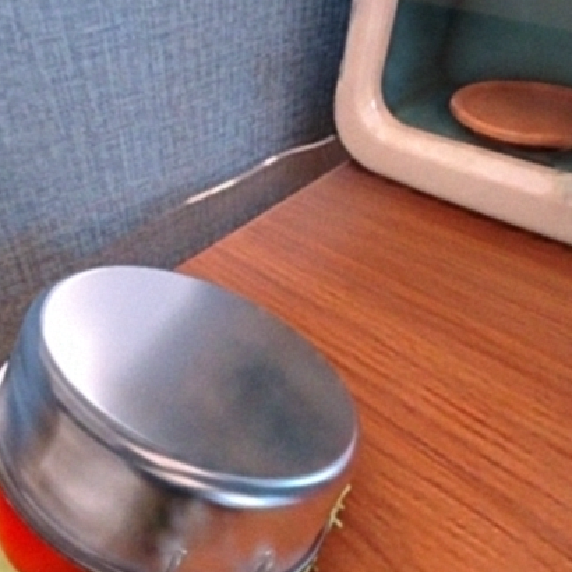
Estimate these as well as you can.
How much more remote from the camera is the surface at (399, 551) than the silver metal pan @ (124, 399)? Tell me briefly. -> Roughly 5.3 cm farther from the camera.
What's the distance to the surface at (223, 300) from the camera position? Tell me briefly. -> The surface at (223, 300) sits about 15.8 cm away.
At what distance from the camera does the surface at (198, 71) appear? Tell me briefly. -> Roughly 29.0 cm.
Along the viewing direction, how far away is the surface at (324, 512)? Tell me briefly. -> Estimated at 11.2 cm.
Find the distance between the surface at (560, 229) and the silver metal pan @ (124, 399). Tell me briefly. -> Best guess: 23.9 cm.
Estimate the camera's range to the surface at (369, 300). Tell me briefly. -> Its depth is about 23.2 cm.
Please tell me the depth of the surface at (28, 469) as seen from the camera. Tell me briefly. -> 9.5 cm or so.
